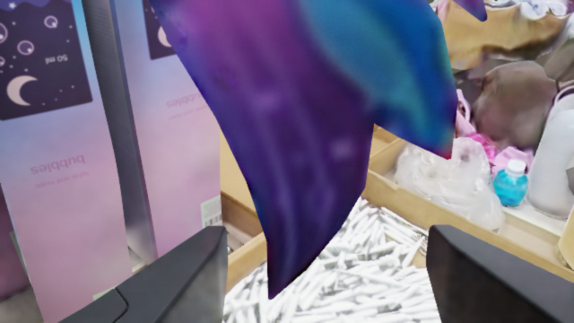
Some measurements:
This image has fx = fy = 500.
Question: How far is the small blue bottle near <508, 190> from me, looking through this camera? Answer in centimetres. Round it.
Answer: Roughly 74 centimetres from the viewpoint.

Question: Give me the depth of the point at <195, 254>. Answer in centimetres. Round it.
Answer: Its depth is about 9 centimetres.

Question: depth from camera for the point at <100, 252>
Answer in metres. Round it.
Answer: I'd say 0.50 metres.

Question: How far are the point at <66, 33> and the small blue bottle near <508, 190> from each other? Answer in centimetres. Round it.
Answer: Straight line: 63 centimetres.

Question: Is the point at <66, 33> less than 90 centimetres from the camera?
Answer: Yep.

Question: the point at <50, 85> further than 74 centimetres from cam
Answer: Nope.

